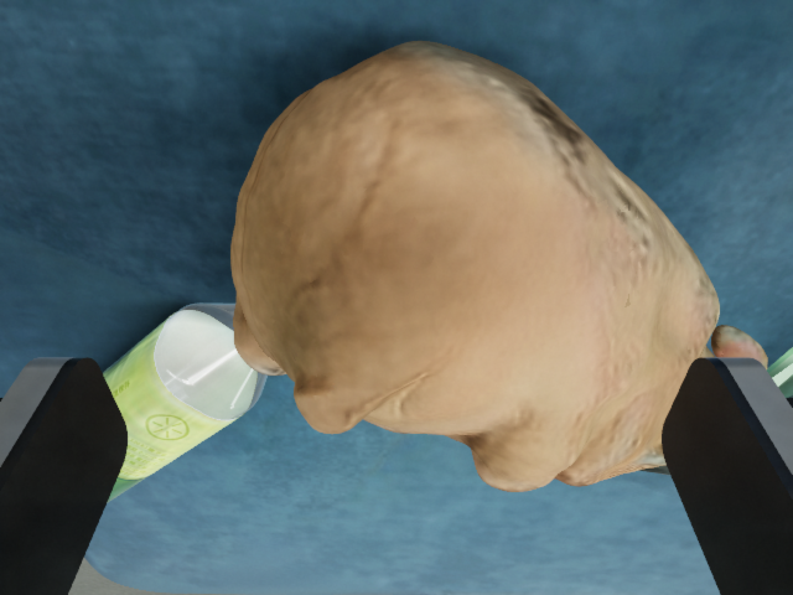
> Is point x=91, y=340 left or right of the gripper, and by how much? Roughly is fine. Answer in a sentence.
To be in line with point x=91, y=340, the fingertips should slide 18 cm to the left.
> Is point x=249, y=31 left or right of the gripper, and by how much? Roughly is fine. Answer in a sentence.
To be in line with point x=249, y=31, the fingertips should slide 6 cm to the left.
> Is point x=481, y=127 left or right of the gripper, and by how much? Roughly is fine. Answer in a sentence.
To be in line with point x=481, y=127, the fingertips should slide 2 cm to the right.
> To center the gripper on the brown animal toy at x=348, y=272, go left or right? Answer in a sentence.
In this image, the brown animal toy sits on the gripper's left.
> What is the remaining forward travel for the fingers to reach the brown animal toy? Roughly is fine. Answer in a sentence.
Along the gripper's pointing direction, the brown animal toy lies ahead of the fingertips by 5 cm.
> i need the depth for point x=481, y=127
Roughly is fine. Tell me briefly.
The depth of point x=481, y=127 is 15 cm.
